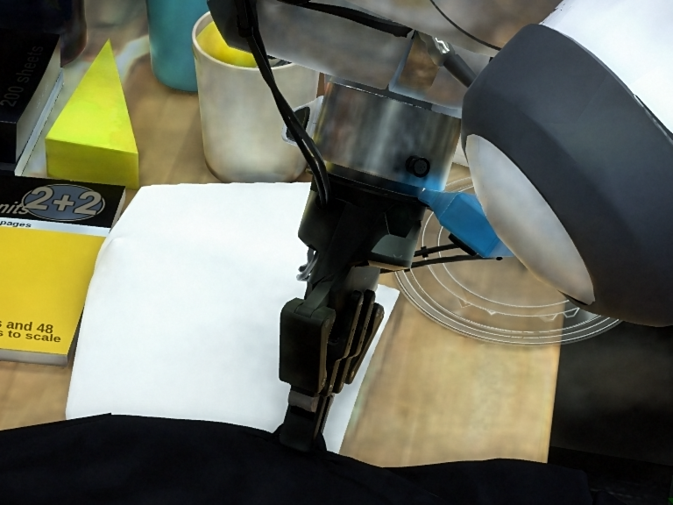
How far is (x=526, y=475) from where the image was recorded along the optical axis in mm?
1046

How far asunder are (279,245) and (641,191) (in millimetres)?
714

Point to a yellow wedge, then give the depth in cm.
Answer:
[87,117], 129.0 cm

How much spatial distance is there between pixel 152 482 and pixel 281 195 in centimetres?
31.0

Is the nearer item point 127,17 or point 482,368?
point 482,368

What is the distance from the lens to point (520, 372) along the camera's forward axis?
3.727ft

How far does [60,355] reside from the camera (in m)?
1.12

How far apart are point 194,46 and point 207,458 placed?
0.35 m

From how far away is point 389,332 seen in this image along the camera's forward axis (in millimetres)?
1163

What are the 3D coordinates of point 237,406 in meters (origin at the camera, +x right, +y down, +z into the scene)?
(-0.064, 0.099, 1.066)

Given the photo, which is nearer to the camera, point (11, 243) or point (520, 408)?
point (520, 408)

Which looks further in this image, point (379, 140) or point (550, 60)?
point (379, 140)

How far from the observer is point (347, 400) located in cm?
107.7

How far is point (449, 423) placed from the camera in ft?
3.59

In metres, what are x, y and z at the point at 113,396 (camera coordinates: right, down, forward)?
(-0.145, 0.094, 1.080)

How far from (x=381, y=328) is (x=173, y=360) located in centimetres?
14.8

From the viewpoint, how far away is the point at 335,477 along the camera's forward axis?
1.02 meters

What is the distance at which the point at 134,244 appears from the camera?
114.9 cm
